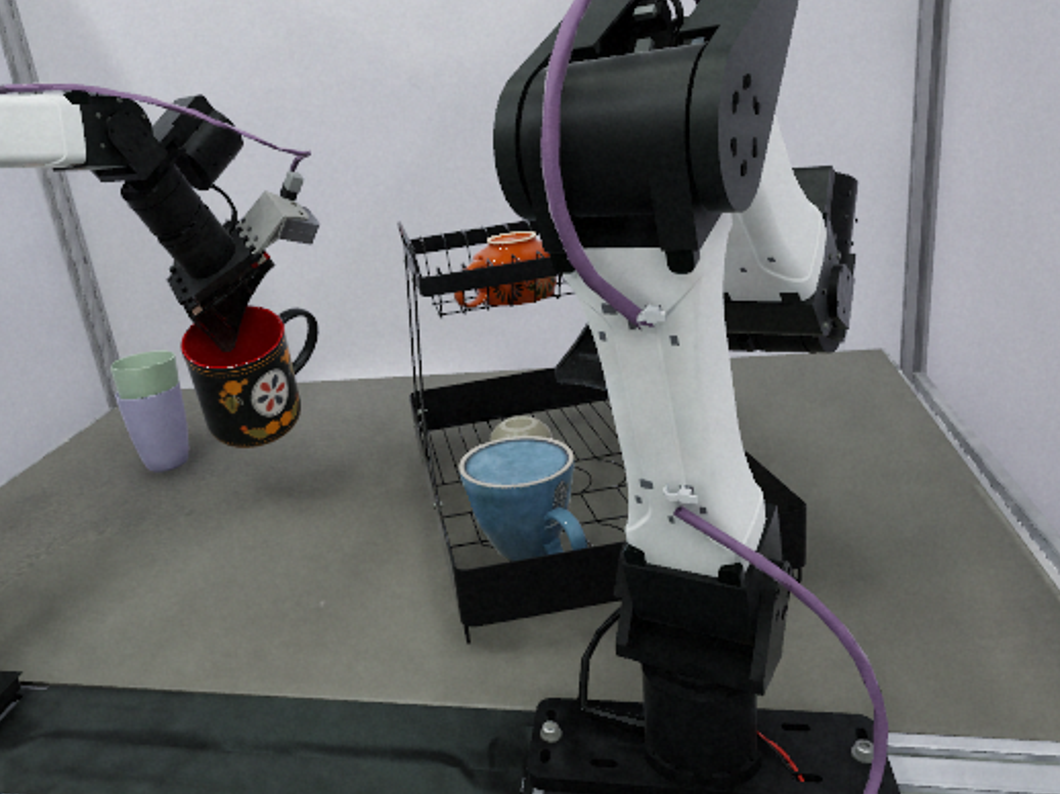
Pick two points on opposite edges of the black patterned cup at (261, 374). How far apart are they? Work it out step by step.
Real size ≈ 13.2 cm
Edges: (243, 319), (282, 435)
Size in the image = √((282 − 243)² + (435 − 319)²) = 122 px
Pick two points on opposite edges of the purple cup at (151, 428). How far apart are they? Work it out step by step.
Real size ≈ 6.9 cm
Edges: (129, 433), (185, 423)
Size in the image = √((185 − 129)² + (433 − 423)²) = 57 px
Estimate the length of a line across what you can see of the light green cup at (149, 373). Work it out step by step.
Real size ≈ 7.6 cm
Edges: (114, 382), (177, 366)
Size in the image = √((177 − 114)² + (382 − 366)²) = 65 px
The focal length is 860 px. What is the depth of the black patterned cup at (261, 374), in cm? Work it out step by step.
Depth = focal length × real size / size in the image = 860 × 13.2 / 122 = 93.0 cm
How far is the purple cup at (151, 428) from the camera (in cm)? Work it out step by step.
Depth = focal length × real size / size in the image = 860 × 6.9 / 57 = 104.1 cm
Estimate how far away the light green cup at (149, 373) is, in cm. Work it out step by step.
Depth = focal length × real size / size in the image = 860 × 7.6 / 65 = 100.6 cm
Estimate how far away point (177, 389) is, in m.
1.069
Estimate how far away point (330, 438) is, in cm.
111.4
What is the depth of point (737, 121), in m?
0.313
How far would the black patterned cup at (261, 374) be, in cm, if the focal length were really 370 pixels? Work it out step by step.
Depth = focal length × real size / size in the image = 370 × 13.2 / 122 = 40.0 cm
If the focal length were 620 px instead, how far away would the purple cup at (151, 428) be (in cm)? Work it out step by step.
Depth = focal length × real size / size in the image = 620 × 6.9 / 57 = 75.1 cm
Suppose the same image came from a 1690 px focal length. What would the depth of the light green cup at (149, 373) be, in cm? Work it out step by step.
Depth = focal length × real size / size in the image = 1690 × 7.6 / 65 = 197.6 cm
